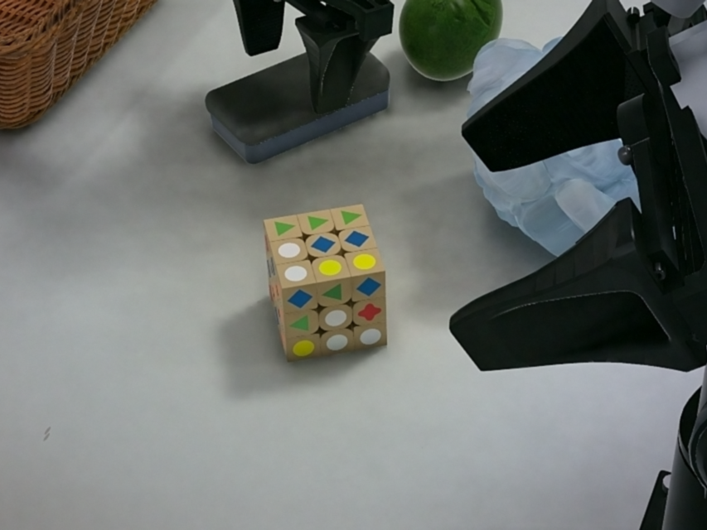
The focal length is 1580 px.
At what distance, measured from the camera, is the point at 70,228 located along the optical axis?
94.4cm

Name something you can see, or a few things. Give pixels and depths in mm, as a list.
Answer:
- wooden puzzle cube (320,248): 842 mm

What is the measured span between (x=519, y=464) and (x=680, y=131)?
35.2cm

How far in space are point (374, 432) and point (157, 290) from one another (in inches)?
6.47

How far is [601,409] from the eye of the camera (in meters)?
0.828

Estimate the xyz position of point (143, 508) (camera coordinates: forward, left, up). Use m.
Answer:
(0.786, 0.104, -0.121)

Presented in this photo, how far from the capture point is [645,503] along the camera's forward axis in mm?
782

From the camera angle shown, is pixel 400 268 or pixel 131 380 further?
pixel 400 268

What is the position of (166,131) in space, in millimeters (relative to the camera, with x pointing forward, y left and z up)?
(1012, 120, 86)

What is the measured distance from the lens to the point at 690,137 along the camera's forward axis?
477 millimetres

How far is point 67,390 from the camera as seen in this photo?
33.32 inches

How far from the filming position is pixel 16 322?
88.5 centimetres

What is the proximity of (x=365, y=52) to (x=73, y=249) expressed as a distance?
0.209 m

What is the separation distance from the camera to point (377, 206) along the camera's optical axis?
95.2cm

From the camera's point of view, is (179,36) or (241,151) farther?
(179,36)

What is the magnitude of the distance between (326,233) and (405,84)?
0.731 feet

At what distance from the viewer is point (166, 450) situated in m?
0.814
